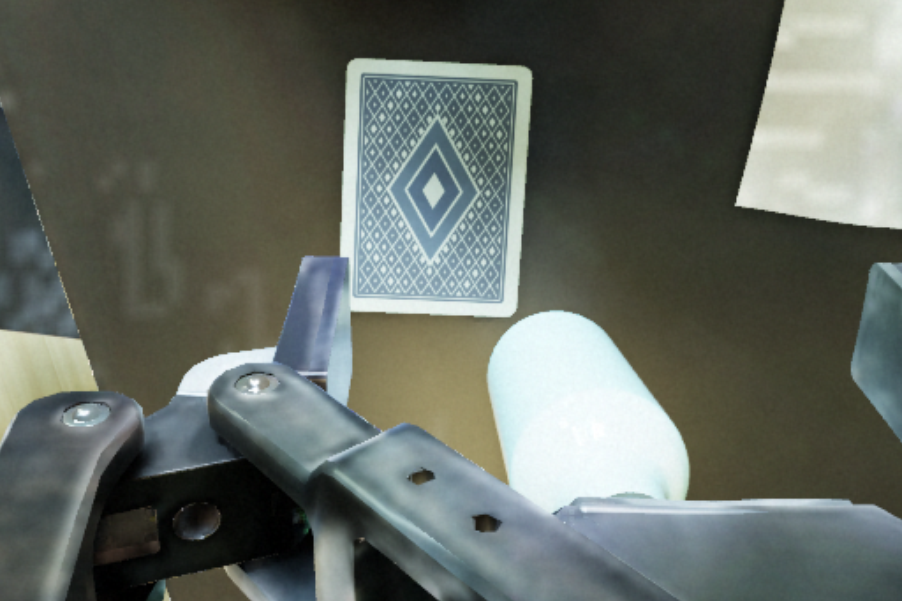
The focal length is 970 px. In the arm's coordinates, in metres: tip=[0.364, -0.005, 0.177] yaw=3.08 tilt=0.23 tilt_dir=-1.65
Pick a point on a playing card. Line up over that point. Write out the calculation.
Playing card: pixel (425, 182)
Where the gripper would land: (508, 183)
Error right in the picture ~ -0.028 m
Error up in the picture ~ -0.001 m
Picture right, in the arm's axes = (cos(yaw), sin(yaw)) = (cos(3.08), sin(3.08)) = (-0.998, 0.062)
Picture up, in the arm's axes = (-sin(yaw), cos(yaw)) = (-0.062, -0.998)
Move = error right * picture right + error up * picture up = -0.028 * (-0.998, 0.062) + (-0.001) * (-0.062, -0.998) = (0.028, -0.001) m
Goal = tip + move = (0.364, -0.005) + (0.028, -0.001) = (0.392, -0.006) m
Distance to move = sqrt(0.028**2 + (-0.001)**2) = 0.028 m
Lined up before the move (within 0.02 m)? 0.028 >= 0.02, so no
